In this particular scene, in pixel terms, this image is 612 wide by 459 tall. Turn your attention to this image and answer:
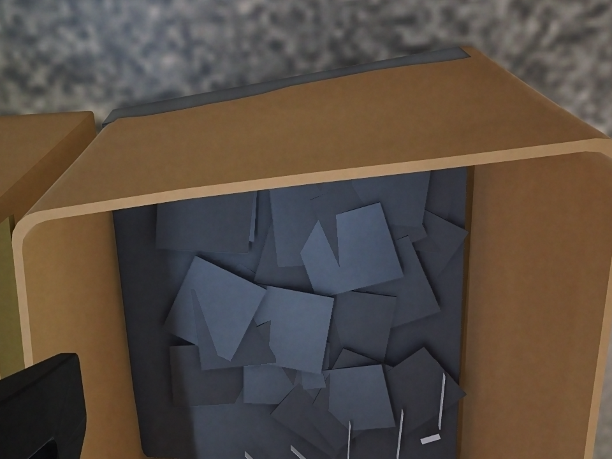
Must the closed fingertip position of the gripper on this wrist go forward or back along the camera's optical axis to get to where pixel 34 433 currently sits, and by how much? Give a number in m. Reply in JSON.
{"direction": "back", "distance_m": 0.024}

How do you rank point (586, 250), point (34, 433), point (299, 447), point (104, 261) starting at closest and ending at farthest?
1. point (34, 433)
2. point (586, 250)
3. point (104, 261)
4. point (299, 447)

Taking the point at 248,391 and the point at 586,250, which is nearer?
the point at 586,250

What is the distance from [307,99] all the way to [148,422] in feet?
1.18

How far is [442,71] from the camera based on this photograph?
0.55 metres

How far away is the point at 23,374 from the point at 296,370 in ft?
1.92

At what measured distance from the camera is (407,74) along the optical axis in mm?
554

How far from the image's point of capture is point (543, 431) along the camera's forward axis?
0.51 m

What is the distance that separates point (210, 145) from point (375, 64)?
8.29 inches

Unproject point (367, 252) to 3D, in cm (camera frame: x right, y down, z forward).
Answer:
(5.1, 1.9, 62.1)

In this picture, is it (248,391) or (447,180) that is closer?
(447,180)

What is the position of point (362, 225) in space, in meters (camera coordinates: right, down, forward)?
(0.046, -0.003, 0.613)

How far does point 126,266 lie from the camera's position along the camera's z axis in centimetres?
64.0

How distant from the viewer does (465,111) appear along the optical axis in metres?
0.44

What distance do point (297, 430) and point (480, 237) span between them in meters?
0.25

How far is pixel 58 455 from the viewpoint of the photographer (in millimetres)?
107

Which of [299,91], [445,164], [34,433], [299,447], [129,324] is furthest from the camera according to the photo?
[299,447]

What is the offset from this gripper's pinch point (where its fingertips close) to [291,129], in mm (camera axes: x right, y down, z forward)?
(-18, -87, 337)

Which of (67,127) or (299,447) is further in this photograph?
(299,447)

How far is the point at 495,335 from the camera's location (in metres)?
0.61

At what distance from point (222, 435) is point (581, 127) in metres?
0.47

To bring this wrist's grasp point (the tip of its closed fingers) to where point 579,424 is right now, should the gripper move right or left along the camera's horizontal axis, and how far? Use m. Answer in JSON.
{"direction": "right", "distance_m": 0.152}

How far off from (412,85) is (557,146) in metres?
0.18

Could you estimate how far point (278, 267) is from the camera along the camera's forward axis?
0.64 meters

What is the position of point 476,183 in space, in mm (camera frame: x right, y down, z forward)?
(148, -40, 650)

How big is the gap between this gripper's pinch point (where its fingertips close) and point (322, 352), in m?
0.54

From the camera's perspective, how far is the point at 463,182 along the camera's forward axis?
0.61 metres
